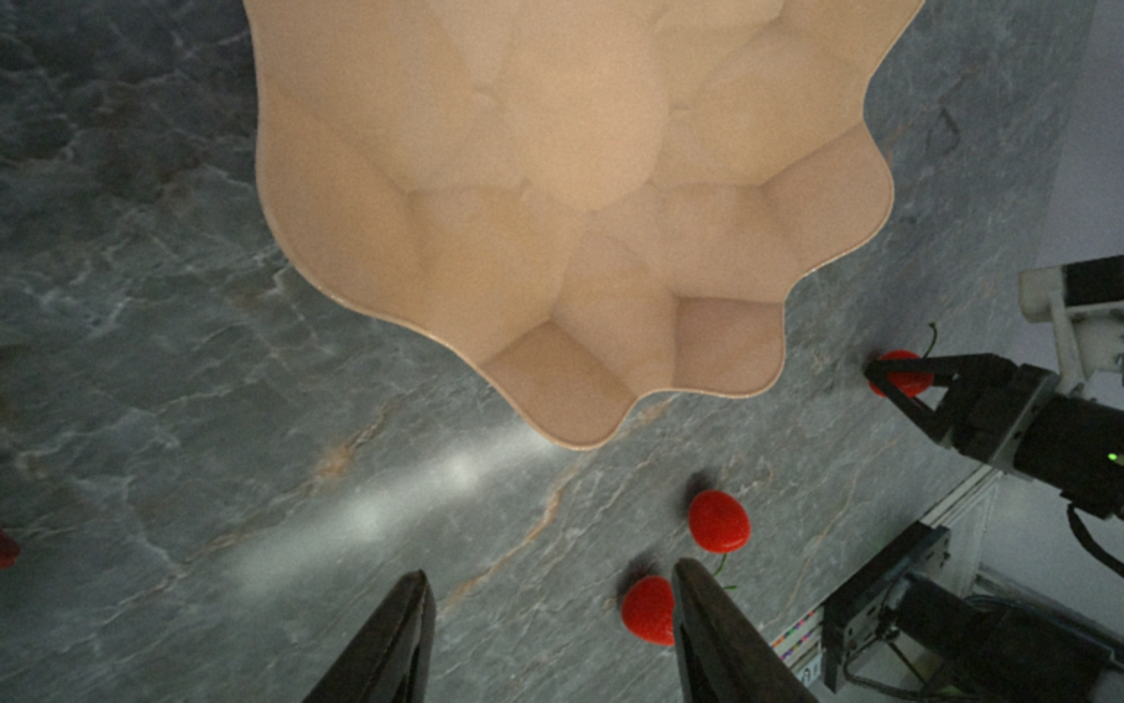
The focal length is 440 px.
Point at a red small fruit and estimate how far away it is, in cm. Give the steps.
Position in the image: (716, 526)
Endpoints: (695, 541), (747, 514)
Size in pixels = sqrt((747 - 695)^2 + (541 - 514)^2) = 59 px
True size: about 3.7 cm
Depth = focal length * true size / size in pixels = 440 * 3.7 / 59 = 27.6 cm
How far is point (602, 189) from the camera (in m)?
0.196
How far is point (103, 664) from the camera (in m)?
0.158
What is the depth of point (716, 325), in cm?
19.8
